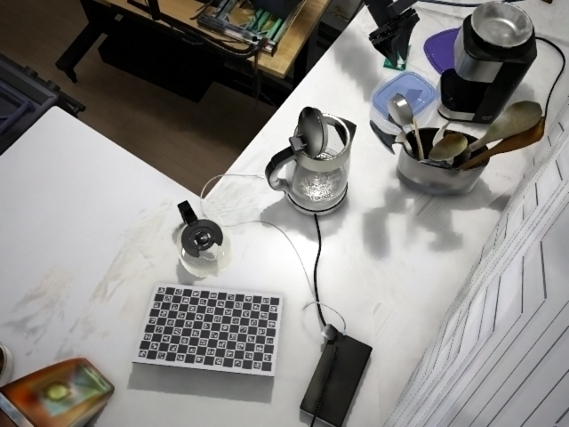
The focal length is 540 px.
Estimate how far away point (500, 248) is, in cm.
103.3
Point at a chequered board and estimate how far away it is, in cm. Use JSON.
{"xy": [175, 319], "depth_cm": 118.9}
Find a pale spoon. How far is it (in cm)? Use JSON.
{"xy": [523, 116], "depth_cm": 115.1}
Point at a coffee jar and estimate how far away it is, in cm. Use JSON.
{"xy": [195, 245], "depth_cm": 120.4}
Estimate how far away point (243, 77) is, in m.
2.47
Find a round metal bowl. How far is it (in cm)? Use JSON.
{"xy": [495, 21], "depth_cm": 127.9}
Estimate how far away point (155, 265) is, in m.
1.28
